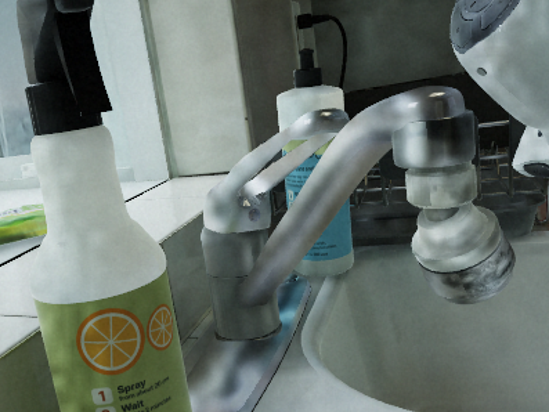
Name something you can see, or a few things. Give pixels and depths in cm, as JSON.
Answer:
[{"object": "green packet", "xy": [7, 232], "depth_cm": 50.4}]

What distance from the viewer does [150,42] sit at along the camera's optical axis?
0.73m

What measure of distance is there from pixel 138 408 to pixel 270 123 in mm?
564

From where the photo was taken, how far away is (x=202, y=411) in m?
0.36

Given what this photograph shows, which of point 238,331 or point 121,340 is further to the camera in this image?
point 238,331

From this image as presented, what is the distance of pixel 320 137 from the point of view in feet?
1.23

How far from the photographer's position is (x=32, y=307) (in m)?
0.35

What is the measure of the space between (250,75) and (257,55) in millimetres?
48

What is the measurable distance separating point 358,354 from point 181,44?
0.41 meters

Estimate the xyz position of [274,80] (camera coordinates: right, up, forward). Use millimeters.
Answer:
(-1, 171, 837)

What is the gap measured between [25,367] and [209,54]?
48.9 centimetres

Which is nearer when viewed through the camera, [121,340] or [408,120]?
[408,120]

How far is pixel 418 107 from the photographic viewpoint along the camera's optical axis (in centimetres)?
21.2

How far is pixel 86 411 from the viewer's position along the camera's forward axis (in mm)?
274

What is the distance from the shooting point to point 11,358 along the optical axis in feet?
0.97

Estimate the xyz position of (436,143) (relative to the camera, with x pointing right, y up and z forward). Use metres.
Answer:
(0.055, 0.021, 0.212)

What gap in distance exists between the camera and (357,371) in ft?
1.97

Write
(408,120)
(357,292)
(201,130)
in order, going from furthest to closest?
1. (201,130)
2. (357,292)
3. (408,120)
